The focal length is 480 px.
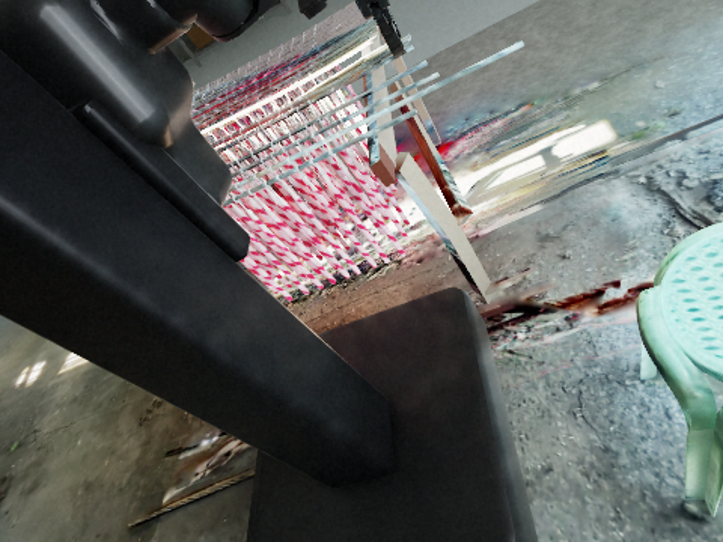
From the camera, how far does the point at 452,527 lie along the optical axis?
0.810 metres

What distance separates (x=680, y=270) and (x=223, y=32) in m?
0.720

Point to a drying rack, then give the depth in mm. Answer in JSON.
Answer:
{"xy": [401, 164], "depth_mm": 908}

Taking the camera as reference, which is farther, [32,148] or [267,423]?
[267,423]

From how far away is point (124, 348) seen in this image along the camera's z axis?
581 millimetres

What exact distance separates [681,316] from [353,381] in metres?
0.552

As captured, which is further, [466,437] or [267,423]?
[466,437]

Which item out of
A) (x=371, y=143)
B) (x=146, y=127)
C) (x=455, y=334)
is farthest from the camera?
(x=455, y=334)

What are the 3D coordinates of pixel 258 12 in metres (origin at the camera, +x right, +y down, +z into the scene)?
(-0.124, -0.314, 0.586)

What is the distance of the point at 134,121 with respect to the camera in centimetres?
56.0

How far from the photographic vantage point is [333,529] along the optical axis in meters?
0.917

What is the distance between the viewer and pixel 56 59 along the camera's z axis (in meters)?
0.512

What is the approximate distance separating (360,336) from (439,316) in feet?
0.680

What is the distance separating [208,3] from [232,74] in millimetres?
1084

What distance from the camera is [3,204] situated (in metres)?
0.428

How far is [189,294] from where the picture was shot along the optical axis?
588 mm

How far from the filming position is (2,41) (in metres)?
0.503

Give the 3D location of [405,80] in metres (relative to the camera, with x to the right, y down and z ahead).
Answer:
(0.168, -0.707, 1.760)
